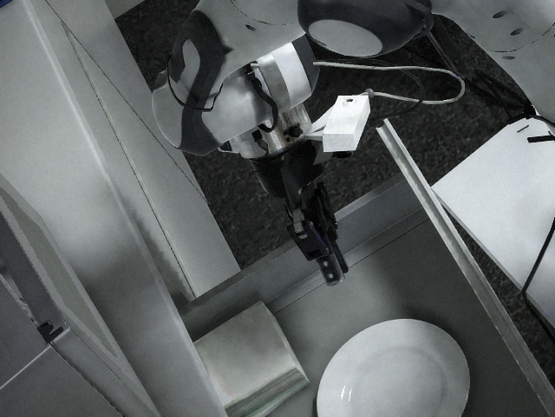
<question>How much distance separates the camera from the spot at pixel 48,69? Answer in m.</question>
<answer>2.65 meters</answer>
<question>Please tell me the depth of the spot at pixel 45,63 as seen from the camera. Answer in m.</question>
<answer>2.66 meters</answer>
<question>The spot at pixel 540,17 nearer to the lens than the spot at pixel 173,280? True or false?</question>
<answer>true</answer>
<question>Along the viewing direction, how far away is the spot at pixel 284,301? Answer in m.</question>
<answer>2.58 meters</answer>
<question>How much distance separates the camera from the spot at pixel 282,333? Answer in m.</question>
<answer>2.54 meters</answer>
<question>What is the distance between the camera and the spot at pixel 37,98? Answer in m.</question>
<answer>2.64 meters</answer>
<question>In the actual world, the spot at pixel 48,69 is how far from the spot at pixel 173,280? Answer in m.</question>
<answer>0.32 meters</answer>
